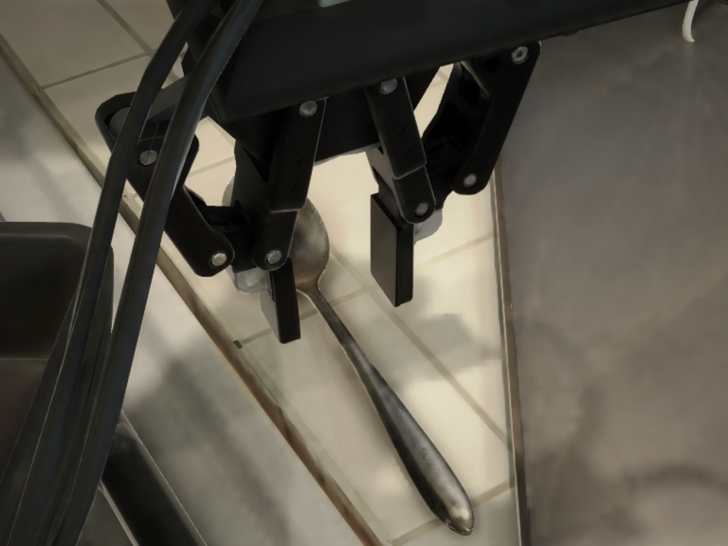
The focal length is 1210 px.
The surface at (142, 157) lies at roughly 34.0 cm from the camera.
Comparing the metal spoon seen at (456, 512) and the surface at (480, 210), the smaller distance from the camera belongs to the metal spoon seen at (456, 512).
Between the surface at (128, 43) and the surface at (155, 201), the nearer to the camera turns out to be the surface at (155, 201).
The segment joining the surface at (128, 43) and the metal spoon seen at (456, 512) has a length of 35.3 cm.
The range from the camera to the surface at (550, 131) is 53.2 cm.
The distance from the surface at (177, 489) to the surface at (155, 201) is 23.0 cm.
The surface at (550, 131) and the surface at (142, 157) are 24.2 cm apart.
